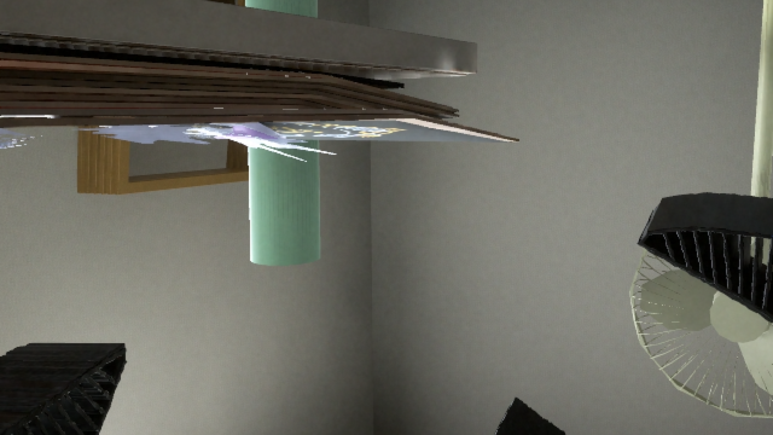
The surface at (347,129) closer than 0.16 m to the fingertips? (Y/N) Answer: N
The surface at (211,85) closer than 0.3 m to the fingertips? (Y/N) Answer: Y
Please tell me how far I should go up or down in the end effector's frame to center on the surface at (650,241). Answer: down by 0.037 m
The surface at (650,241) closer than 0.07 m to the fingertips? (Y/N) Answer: N
